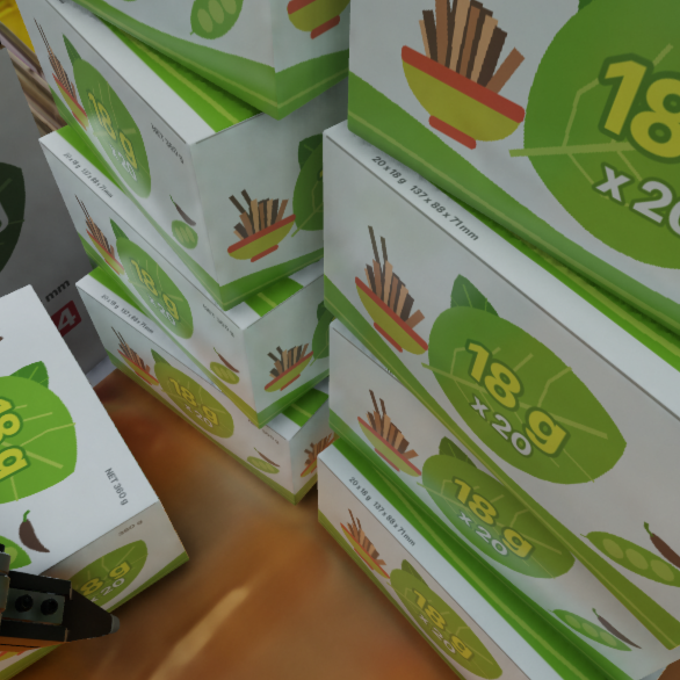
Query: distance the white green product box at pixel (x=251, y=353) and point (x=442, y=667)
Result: approximately 6.6 inches
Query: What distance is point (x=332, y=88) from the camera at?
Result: approximately 7.6 inches
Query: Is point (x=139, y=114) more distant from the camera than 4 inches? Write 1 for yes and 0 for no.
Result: 1
